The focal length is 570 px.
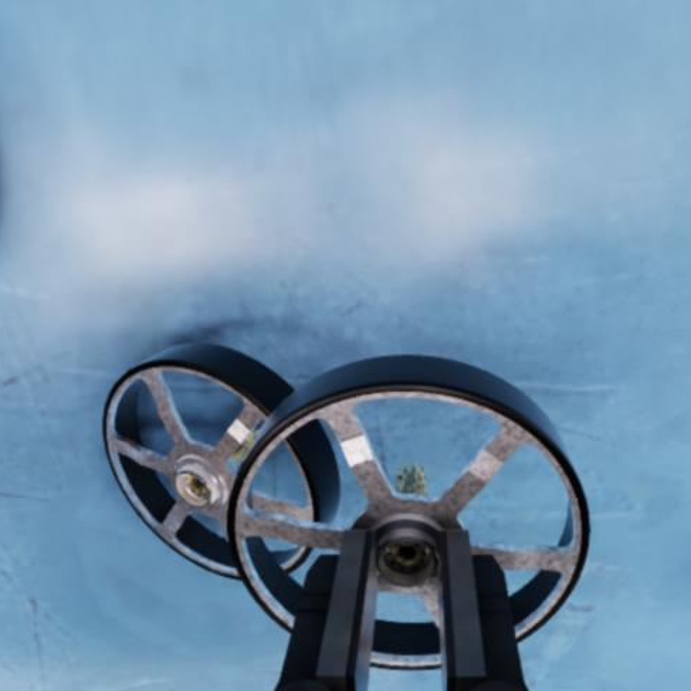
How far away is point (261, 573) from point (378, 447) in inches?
3.03

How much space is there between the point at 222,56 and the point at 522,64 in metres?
0.088

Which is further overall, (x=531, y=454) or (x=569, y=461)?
(x=531, y=454)

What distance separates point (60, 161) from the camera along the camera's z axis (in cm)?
19.4

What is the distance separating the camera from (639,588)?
228 mm

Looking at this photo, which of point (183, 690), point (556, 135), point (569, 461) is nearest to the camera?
point (569, 461)

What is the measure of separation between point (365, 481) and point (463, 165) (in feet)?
0.338

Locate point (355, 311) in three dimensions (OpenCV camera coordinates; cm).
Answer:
(0.6, -1.3, 19.8)

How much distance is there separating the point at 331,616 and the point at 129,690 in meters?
0.237

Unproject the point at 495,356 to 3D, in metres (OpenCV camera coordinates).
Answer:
(0.056, 0.003, 0.197)

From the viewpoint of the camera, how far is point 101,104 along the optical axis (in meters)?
0.185

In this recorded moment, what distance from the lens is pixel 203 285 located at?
0.667 feet

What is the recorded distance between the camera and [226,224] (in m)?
0.193

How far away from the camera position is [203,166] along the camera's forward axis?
187mm

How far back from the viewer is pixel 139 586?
0.265 meters

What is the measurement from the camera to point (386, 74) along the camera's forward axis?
167mm
